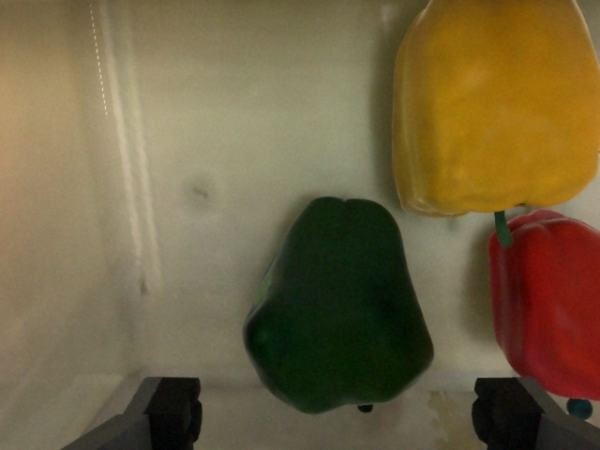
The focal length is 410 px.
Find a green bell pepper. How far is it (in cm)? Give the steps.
Pixel: (315, 335)
Edge pixels: (300, 212), (355, 404)
Size in the image = √((355 − 300)² + (404 − 212)²) = 200 px
True size ≈ 7.8 cm
Distance = focal length × true size / size in the image = 410 × 7.8 / 200 = 16.0 cm
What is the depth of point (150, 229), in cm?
20.8
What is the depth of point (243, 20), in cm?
17.9
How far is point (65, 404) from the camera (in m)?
0.170
